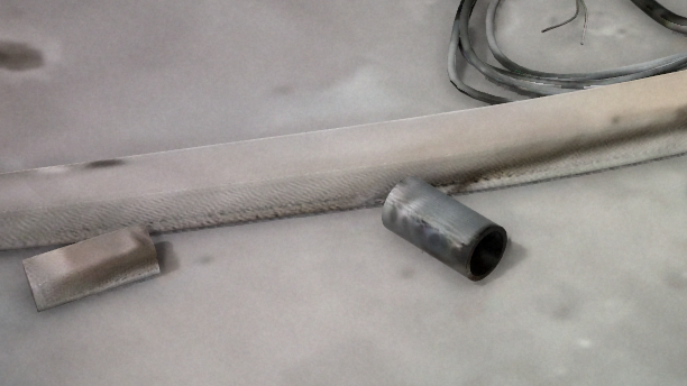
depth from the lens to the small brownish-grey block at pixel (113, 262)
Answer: That's 38.5 inches.
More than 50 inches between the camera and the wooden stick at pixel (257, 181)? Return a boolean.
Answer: false
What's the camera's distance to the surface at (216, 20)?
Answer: It's roughly 45.5 inches from the lens.
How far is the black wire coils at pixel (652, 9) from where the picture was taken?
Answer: Depth: 43.9 inches.
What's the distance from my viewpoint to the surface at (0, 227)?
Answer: Close to 39.5 inches.
